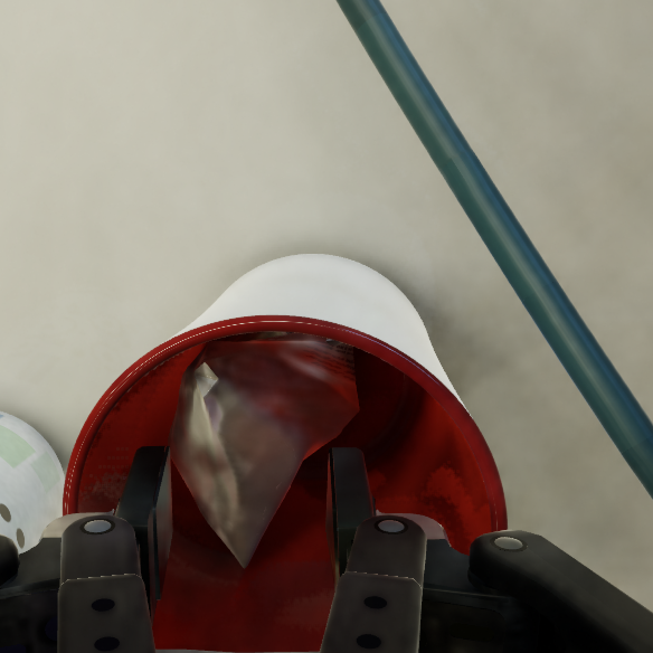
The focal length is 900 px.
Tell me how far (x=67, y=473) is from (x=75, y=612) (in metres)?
0.065

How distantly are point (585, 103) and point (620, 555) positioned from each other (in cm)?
14.4

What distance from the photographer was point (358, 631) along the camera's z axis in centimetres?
11.5

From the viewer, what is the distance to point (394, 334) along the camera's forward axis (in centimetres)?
18.7

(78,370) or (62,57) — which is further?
(78,370)

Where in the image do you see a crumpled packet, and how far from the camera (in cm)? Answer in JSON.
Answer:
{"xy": [223, 461], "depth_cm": 20.2}

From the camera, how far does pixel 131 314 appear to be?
288mm

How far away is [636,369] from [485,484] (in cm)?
12.8

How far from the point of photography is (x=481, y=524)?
0.615ft

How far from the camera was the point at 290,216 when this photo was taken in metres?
0.278

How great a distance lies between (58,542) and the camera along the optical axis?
0.503 ft

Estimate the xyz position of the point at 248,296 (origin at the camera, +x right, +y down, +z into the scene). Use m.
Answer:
(-0.018, -0.007, 0.207)

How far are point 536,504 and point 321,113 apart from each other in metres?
0.142

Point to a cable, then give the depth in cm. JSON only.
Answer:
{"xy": [624, 418], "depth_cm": 17.8}

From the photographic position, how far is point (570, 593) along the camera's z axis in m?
0.133

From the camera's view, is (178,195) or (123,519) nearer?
(123,519)

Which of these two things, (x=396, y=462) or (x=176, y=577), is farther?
(x=396, y=462)

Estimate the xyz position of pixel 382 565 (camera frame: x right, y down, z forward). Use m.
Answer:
(0.009, 0.037, 0.139)

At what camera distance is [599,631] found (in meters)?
0.124
